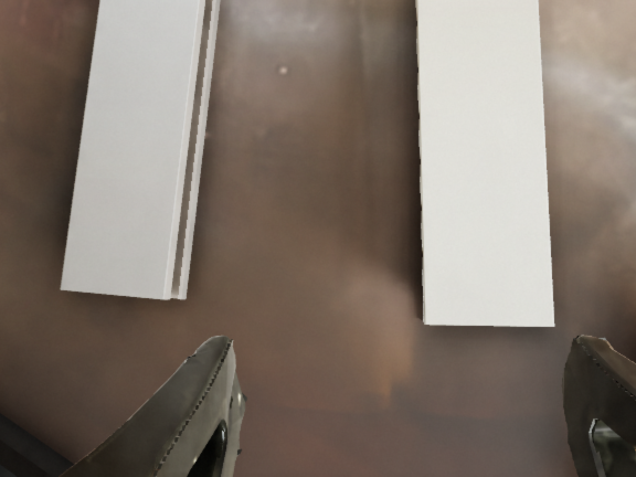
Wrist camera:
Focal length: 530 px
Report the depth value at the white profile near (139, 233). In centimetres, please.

Approximately 19.6 cm.

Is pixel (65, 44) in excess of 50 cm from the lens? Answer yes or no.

No

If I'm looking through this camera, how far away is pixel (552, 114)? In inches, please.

Around 7.5 in.

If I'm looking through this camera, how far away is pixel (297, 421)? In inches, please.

Estimated at 7.8 in.

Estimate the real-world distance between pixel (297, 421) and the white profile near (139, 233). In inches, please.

roughly 3.5 in

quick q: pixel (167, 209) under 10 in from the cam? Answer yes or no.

Yes

